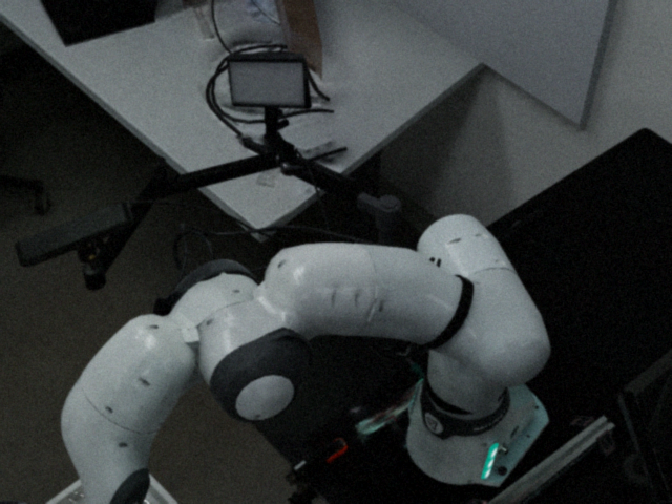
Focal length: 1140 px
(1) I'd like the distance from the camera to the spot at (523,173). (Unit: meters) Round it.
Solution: 2.9 m
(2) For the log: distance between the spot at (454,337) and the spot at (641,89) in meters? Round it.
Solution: 1.3 m
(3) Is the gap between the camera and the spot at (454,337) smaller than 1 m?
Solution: no
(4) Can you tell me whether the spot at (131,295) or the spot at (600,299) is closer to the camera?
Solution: the spot at (600,299)
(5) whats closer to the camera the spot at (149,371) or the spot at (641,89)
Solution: the spot at (149,371)
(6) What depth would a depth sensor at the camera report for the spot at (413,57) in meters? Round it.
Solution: 2.7 m
